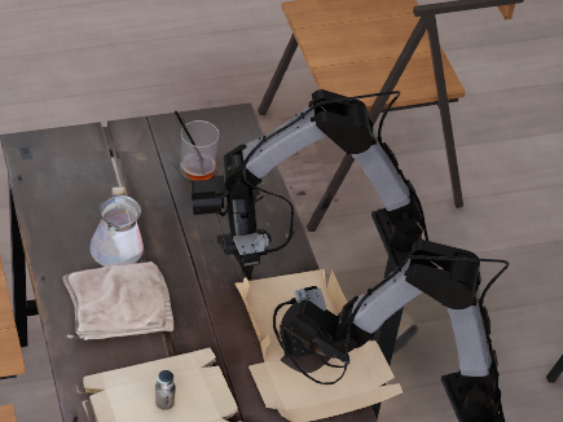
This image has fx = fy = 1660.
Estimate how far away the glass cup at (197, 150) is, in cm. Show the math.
Physical span ≈ 8.0 cm
Endpoints: (181, 149), (217, 152)
Span in pixels = sqrt((217 - 181)^2 + (152 - 149)^2) = 36 px
Depth = focal length * physical span / span in pixels = 1660 * 8.0 / 36 = 368.9 cm
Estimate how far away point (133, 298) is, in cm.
341.3
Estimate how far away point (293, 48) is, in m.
4.591
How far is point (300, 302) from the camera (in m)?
3.170
